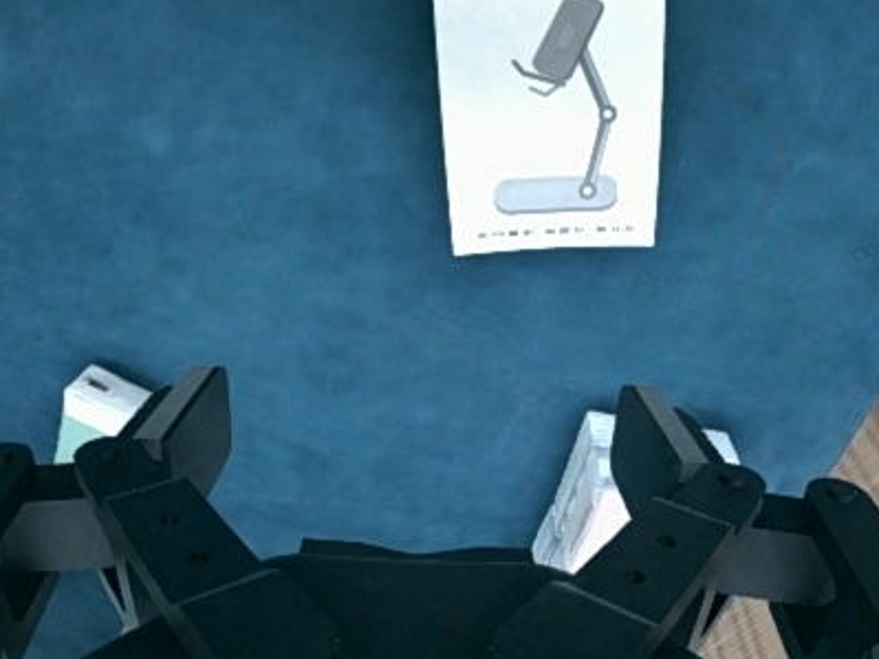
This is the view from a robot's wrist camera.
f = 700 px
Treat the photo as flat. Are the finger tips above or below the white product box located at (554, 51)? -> Below.
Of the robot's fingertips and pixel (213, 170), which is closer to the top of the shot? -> Pixel (213, 170).
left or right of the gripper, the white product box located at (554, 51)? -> Right.
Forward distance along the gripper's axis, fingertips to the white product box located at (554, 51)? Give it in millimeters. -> 64 millimetres.
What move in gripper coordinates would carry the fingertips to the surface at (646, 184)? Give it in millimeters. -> 69 millimetres to the right; 41 millimetres up; 72 millimetres forward.
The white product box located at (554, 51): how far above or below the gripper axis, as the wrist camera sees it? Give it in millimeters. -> 81 millimetres up.
